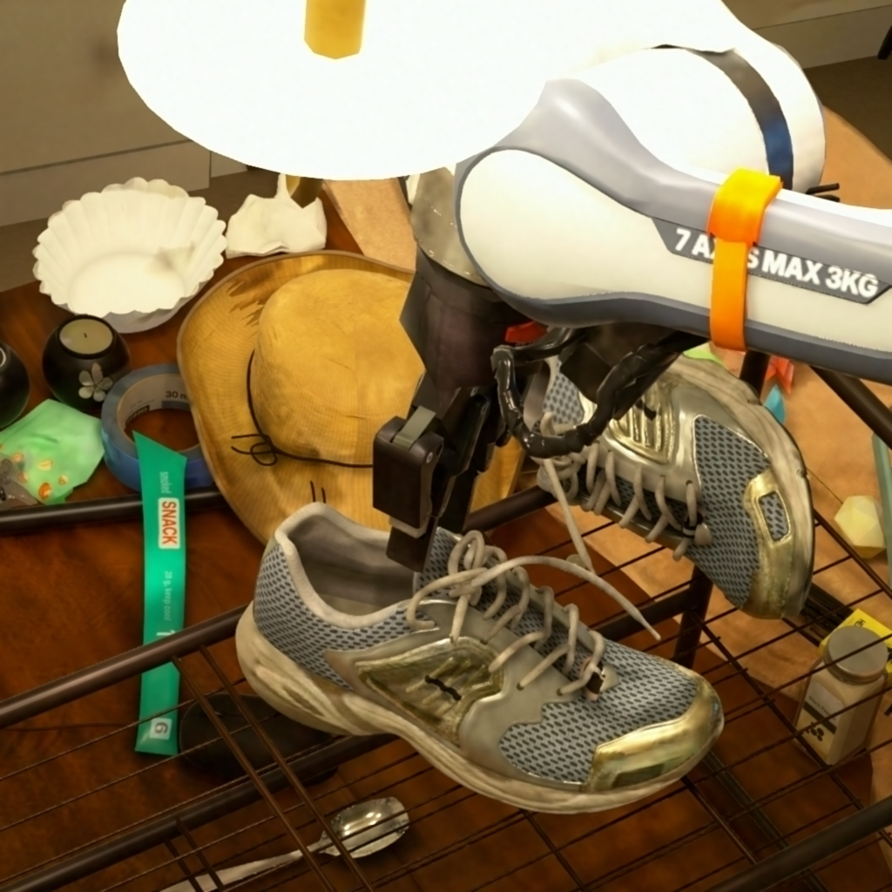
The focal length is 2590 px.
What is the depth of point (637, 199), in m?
1.01
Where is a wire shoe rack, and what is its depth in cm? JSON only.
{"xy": [345, 749], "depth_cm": 161.9}
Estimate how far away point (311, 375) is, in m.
1.89
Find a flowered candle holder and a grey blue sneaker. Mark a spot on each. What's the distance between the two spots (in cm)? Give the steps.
Flowered candle holder: at (77, 361), depth ≈ 197.8 cm
Grey blue sneaker: at (464, 656), depth ≈ 136.0 cm
Gap in the image plane ≈ 34.0 cm
Depth gap = 197.8 - 136.0 = 61.8 cm
Total distance = sqrt(gap in the image plane^2 + depth gap^2) = sqrt(34.0^2 + 61.8^2) = 70.5 cm
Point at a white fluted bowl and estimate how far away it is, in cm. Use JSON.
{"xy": [146, 234], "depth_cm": 213.7}
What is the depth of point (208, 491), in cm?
193.6
